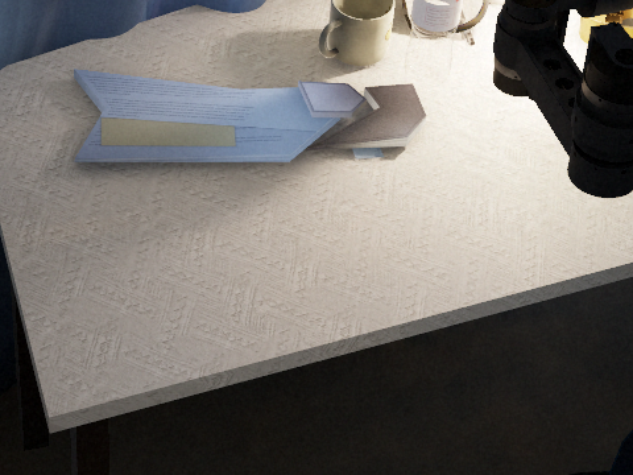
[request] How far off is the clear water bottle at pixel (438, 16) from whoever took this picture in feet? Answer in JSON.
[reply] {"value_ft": 8.2}
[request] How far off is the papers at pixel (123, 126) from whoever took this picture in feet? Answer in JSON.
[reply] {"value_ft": 8.1}
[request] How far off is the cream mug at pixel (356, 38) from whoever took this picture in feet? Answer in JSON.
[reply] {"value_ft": 8.5}
